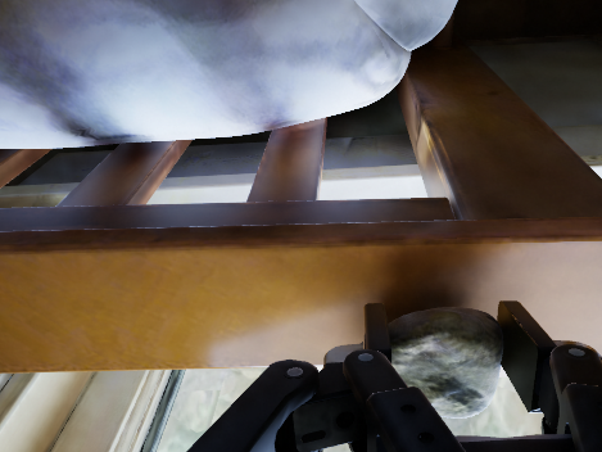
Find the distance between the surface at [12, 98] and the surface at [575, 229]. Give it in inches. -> 10.8
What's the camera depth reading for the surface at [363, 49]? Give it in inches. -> 9.8
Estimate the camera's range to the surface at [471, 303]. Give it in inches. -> 6.8
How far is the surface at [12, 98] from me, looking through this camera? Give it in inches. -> 10.5
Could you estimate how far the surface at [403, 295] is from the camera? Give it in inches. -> 6.8
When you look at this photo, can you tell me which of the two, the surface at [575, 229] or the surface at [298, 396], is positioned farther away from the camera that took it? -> surface at [575, 229]
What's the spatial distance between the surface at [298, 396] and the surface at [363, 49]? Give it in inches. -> 7.6
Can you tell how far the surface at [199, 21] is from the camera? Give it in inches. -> 9.4
